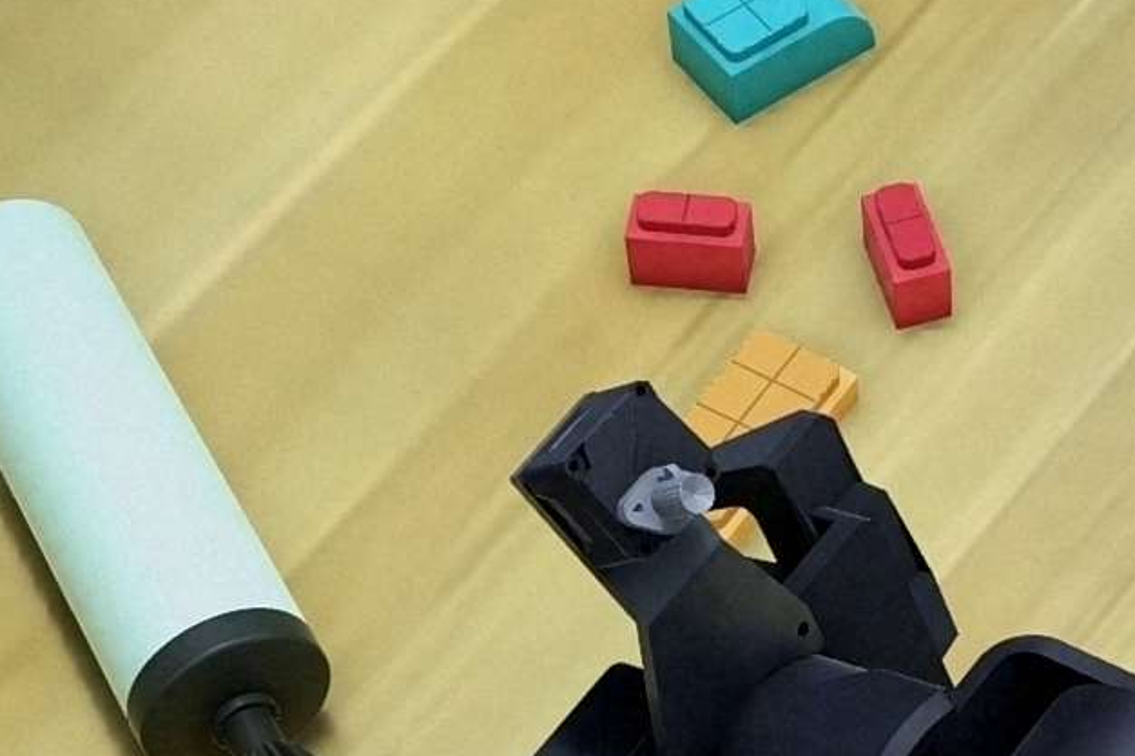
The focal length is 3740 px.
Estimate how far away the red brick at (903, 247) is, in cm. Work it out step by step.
Physical size ≈ 3.7 cm
Edges: (880, 187), (932, 320)
Apparent size = √((932 - 880)² + (320 - 187)²) = 143 px
Depth = focal length × physical size / apparent size = 3740 × 3.7 / 143 = 96.8 cm
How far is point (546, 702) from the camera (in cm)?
92.7
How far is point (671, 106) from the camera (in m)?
1.029
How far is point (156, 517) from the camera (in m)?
0.905
